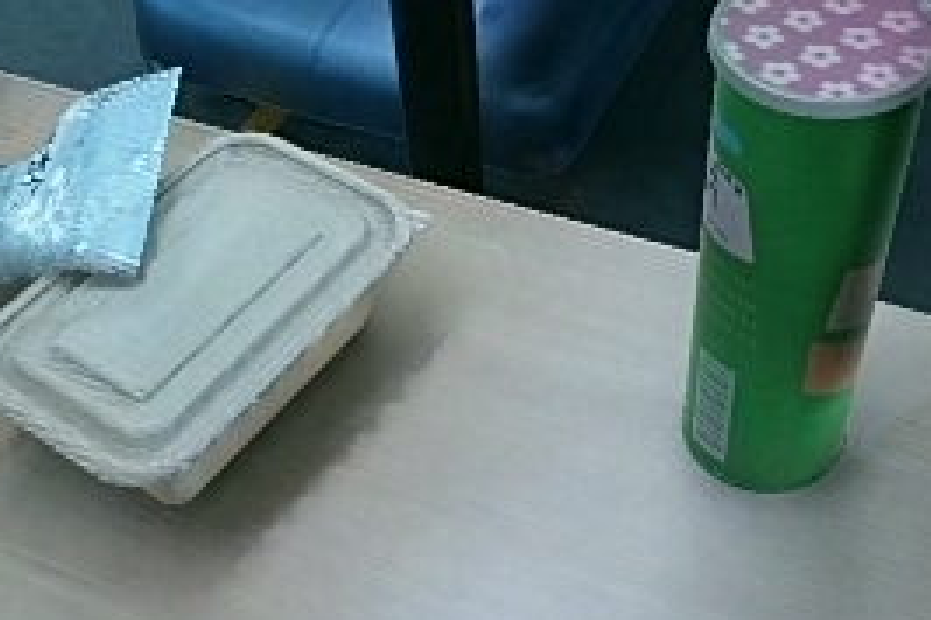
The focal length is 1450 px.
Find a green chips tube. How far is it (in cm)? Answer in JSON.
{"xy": [789, 222], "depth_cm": 46.7}
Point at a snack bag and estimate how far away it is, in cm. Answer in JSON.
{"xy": [113, 190], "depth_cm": 62.1}
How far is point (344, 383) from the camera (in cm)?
63.4
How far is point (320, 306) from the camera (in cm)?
58.9
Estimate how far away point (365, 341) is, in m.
0.648
